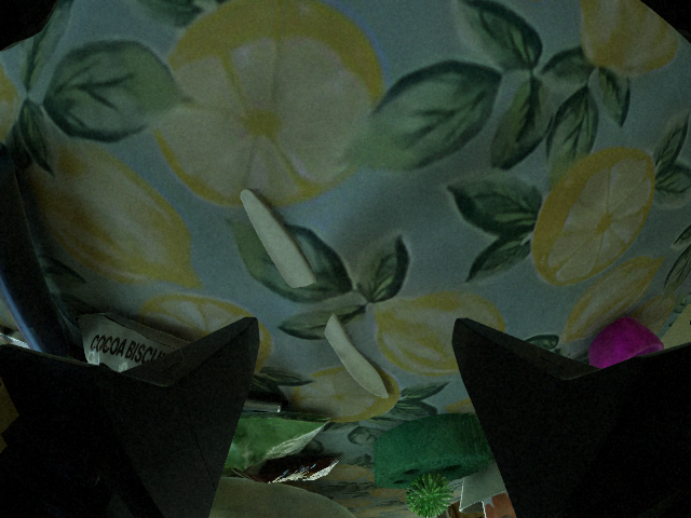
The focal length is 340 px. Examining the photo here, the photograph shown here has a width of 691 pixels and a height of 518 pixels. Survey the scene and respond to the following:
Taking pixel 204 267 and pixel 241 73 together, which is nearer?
pixel 241 73

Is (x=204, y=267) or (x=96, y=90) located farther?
(x=204, y=267)

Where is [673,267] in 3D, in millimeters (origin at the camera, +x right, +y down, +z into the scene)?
(219, 5, 148)

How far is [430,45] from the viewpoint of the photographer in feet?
0.279

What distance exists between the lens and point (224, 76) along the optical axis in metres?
0.089

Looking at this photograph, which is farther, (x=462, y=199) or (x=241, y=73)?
(x=462, y=199)

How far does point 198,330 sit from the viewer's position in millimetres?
160

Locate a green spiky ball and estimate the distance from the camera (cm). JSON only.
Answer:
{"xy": [424, 498], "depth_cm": 20.7}

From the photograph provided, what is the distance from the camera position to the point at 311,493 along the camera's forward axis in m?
0.339

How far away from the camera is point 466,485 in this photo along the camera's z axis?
0.247 m

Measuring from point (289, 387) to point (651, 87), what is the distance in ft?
0.806

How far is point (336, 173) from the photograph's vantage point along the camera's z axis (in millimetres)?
111

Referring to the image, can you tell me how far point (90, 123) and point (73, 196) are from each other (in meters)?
0.036

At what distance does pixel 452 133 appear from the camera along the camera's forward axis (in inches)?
3.94

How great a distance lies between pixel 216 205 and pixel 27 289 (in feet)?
0.351

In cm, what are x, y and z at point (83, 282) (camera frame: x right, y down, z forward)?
(-13.7, 1.2, 13.9)

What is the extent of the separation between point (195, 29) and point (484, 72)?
0.090 metres

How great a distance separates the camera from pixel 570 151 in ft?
0.347

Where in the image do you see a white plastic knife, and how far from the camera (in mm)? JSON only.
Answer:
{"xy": [299, 271], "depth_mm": 135}
